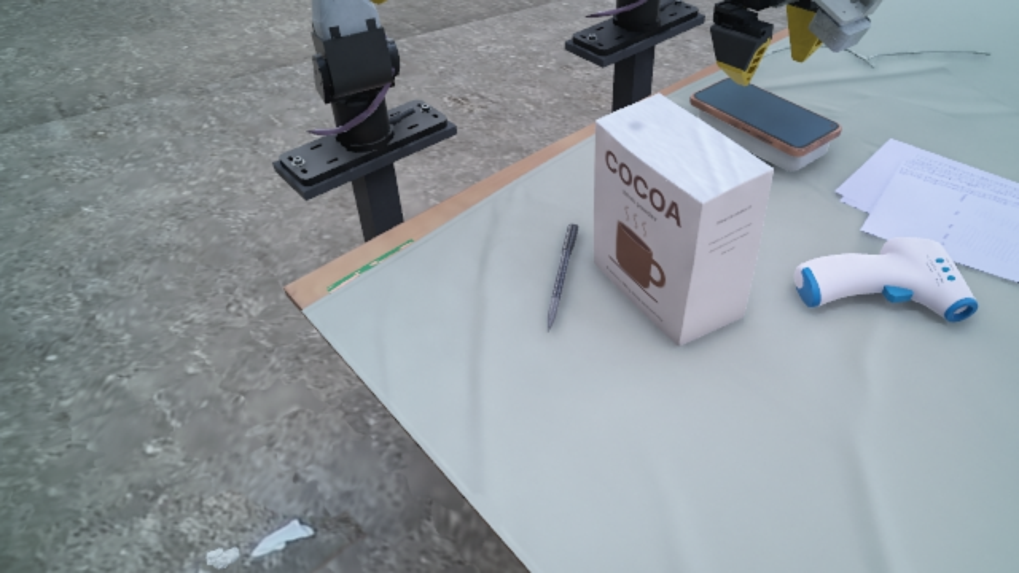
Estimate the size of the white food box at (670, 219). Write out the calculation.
Real size ≈ 18.3 cm
Edges: (652, 321), (690, 113)
Size in pixels = √((690 − 652)² + (321 − 113)²) = 211 px
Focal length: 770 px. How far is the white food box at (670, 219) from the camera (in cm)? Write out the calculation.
Distance from the camera = focal length × real size / size in pixels = 770 × 18.3 / 211 = 66.8 cm
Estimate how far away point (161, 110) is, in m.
2.122
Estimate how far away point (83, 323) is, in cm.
143.1
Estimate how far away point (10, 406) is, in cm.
127.0
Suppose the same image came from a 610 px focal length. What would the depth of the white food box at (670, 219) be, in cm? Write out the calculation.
Distance from the camera = focal length × real size / size in pixels = 610 × 18.3 / 211 = 52.9 cm
